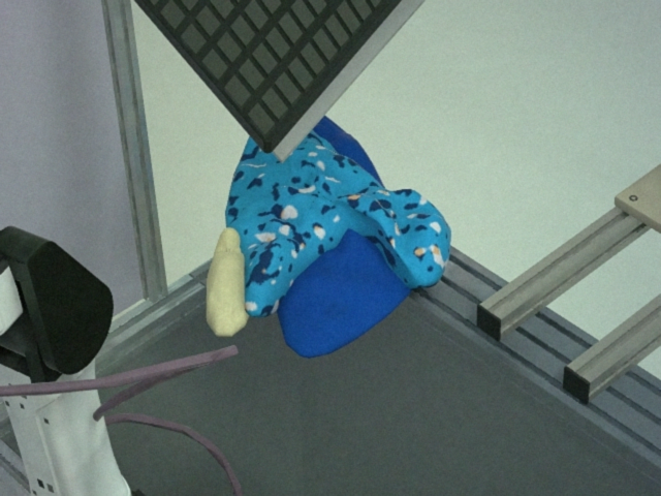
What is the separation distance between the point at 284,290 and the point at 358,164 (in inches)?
7.15

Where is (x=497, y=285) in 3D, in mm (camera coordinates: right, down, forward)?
(171, 39, 1610)

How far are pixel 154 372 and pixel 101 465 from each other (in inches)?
8.62

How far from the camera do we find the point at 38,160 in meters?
1.406

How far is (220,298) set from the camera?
153.0cm

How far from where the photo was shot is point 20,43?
1.327 metres

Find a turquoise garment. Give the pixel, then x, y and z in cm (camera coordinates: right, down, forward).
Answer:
(291, 230), at (-3.9, -1.7, 158.2)

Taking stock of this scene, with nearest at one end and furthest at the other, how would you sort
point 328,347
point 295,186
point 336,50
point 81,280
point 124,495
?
point 81,280 < point 124,495 < point 336,50 < point 328,347 < point 295,186

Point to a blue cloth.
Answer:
(340, 310)

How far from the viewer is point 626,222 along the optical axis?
1616 millimetres

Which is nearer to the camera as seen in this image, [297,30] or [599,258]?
[297,30]

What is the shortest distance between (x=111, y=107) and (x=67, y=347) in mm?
490

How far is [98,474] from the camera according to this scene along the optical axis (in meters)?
1.127

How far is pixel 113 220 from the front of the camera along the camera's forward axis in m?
1.513

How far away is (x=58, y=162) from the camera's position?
4.674ft

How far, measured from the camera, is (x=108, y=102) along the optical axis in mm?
1435

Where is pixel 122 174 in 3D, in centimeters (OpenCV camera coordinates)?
(-19.7, -7.0, 149.2)

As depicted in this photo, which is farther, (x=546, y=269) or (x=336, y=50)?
(x=546, y=269)

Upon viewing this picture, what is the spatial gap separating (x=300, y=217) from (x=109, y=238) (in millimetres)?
197
